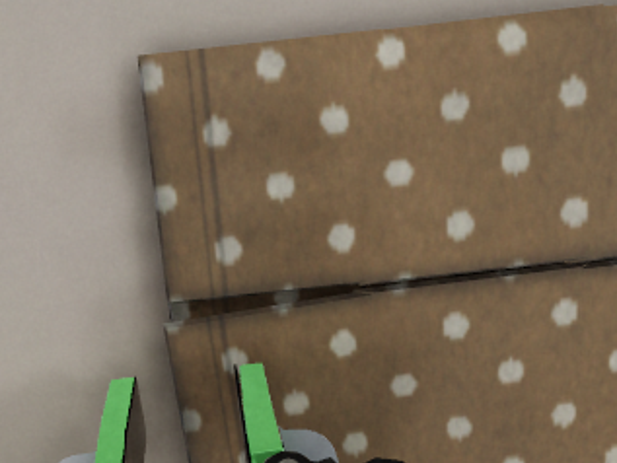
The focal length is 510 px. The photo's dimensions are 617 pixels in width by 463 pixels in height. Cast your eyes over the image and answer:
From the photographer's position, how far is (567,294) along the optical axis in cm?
18.6

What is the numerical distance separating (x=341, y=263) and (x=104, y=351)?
0.08 meters

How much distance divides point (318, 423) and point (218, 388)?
0.04 metres

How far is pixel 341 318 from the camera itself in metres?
0.17

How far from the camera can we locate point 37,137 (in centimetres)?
14.8

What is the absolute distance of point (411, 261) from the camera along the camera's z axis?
17.0 cm

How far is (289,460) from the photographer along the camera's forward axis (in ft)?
0.36

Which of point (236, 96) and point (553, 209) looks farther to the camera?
point (553, 209)

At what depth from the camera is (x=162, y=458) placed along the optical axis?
0.17 metres

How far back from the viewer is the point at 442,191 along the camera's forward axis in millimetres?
170

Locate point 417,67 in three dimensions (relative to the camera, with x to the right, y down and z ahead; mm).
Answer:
(30, -49, 164)

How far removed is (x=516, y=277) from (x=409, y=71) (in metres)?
0.07

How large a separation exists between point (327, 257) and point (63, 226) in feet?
0.28

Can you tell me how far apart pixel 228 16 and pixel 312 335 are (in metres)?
0.10

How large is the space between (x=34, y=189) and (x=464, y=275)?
14.3 centimetres

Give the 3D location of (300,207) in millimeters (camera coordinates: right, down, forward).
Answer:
(-4, -7, 161)

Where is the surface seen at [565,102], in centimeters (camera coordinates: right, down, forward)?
(7.4, -3.8, 17.6)

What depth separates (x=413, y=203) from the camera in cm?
16.8

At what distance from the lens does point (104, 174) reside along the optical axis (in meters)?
0.15
